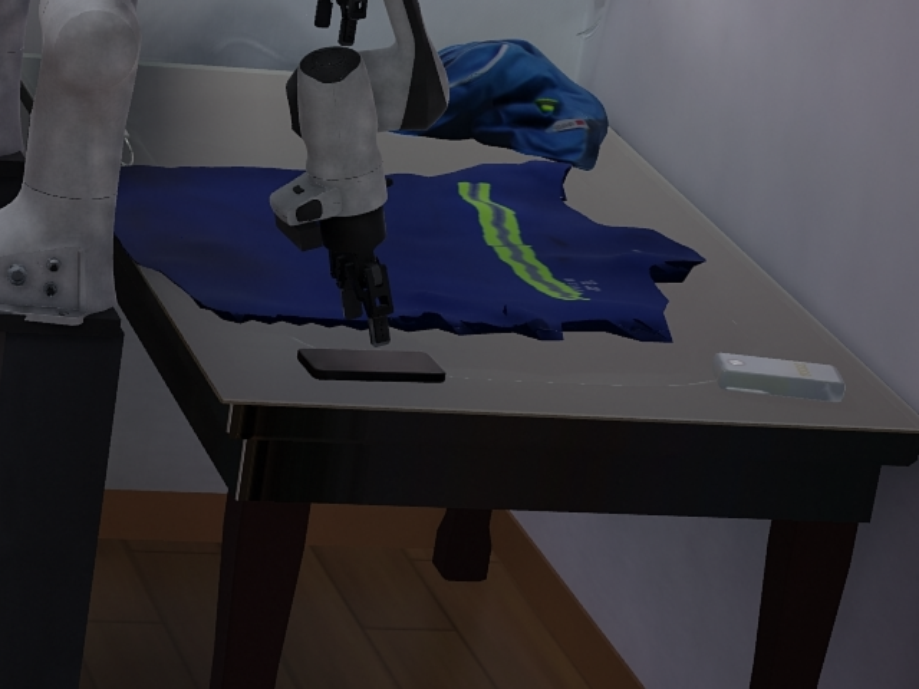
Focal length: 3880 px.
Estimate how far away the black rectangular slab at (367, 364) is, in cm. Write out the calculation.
True size: about 16.7 cm
Edges: (301, 363), (442, 367)
Apparent size = sqrt((442 - 301)^2 + (367 - 363)^2) = 141 px
Depth = focal length * true size / apparent size = 3880 * 16.7 / 141 = 459.5 cm
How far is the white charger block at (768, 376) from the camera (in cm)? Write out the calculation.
True size: about 16.0 cm
Edges: (712, 370), (845, 385)
Apparent size = sqrt((845 - 712)^2 + (385 - 370)^2) = 134 px
Depth = focal length * true size / apparent size = 3880 * 16.0 / 134 = 463.3 cm
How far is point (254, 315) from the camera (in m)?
4.606
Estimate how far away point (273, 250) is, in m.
4.871
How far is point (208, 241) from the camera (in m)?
4.859
